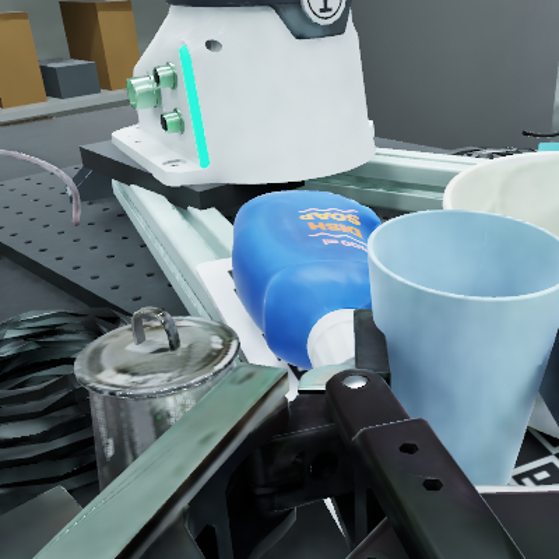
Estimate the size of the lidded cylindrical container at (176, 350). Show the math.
True size ≈ 5.6 cm
Opposite edges: (81, 352), (238, 352)
Size in the image = 238 - 81 = 157 px
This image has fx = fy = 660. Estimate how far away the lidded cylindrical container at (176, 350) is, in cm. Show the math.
Depth = focal length · true size / size in the image = 660 · 5.6 / 157 = 23.5 cm
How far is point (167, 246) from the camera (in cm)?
39.2
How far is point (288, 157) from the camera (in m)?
0.424
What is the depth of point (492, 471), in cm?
16.5
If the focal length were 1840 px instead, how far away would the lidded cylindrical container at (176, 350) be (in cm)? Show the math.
Depth = focal length · true size / size in the image = 1840 · 5.6 / 157 = 65.6 cm
